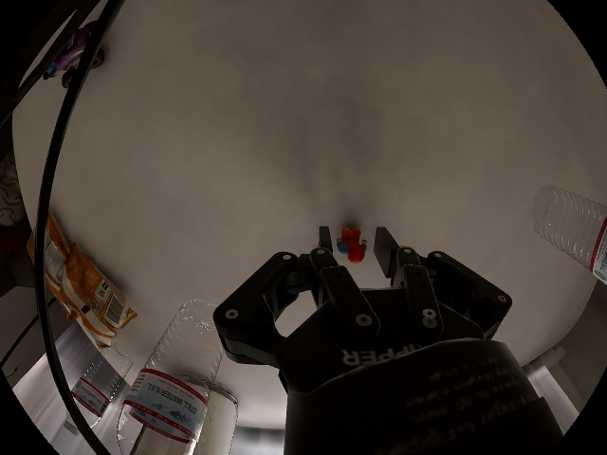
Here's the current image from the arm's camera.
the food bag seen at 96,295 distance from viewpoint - 8 in
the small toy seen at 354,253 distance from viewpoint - 6 in
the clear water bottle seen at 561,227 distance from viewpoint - 5 in
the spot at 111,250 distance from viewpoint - 8 in
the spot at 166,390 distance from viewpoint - 4 in
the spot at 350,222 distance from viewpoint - 7 in
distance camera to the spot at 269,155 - 7 in
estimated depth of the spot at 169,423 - 4 in
